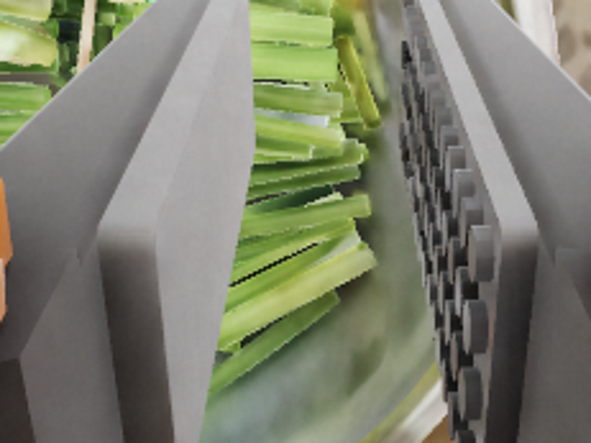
Which one is less deep in the scene, the point at (57, 106) or the thin green vegetable stick @ (275, 24)?
the point at (57, 106)

Which one is less deep in the scene, the point at (231, 129) or the point at (257, 285)?
the point at (231, 129)

Which one is less deep in the scene, the point at (200, 298) or the point at (295, 267)?
the point at (200, 298)

Tell me how far it is between the thin green vegetable stick @ (275, 24) and the point at (295, 267). (Unit: inches) Roughly is fine. Spell it out.
three inches

For this image, determine the depth of the point at (287, 190). (Unit: inches) Roughly is fine. Spell it out.
ten inches

